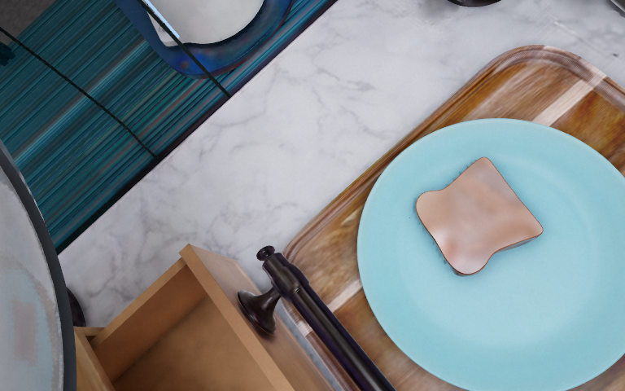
- What's the 3D distance point [605, 300] to the toast near [466, 232], in centimeters? Roughly is fine.
- ~13 cm
- Give me the range from the camera to the toast near [466, 232]. Give it in centimeters. Roughly is fine.
- ~42 cm
- Based on this photo, what's the distance between point [318, 157] and point [261, 300], in centimeters? Roughly is fine.
- ~19 cm
- i need the depth for point [433, 22]
Give it in centimeters. Roughly is fine.
- ~52 cm
- Compute the depth of point [89, 148] in camera coordinates. Give it in centimeters. Roughly is fine.
- ~62 cm
